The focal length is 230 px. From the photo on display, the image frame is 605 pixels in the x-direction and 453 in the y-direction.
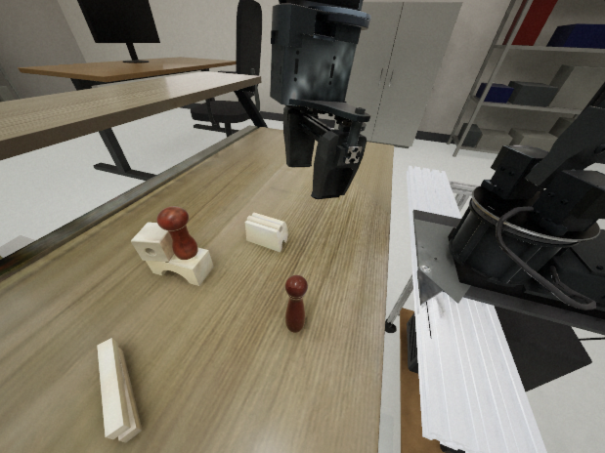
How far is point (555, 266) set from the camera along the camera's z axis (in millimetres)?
227

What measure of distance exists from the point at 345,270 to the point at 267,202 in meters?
0.182

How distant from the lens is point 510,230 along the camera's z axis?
22.0cm

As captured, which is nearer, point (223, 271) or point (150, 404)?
point (150, 404)

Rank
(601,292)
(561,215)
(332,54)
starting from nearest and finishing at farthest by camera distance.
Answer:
1. (332,54)
2. (561,215)
3. (601,292)

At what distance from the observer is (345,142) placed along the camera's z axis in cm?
14.1

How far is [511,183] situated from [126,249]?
45.6 cm

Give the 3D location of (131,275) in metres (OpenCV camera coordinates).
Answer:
(-0.198, 0.057, 0.257)

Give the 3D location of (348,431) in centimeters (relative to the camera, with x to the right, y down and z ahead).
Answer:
(3.3, 14.8, 16.2)

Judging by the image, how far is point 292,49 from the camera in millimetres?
124

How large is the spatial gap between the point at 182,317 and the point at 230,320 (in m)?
0.048

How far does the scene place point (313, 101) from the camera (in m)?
0.143

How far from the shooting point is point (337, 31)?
0.417ft

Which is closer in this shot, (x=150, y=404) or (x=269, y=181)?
(x=150, y=404)

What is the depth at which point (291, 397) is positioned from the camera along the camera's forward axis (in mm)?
176

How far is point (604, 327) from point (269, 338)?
1.123 feet

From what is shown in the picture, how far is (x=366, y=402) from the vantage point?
6.91 inches
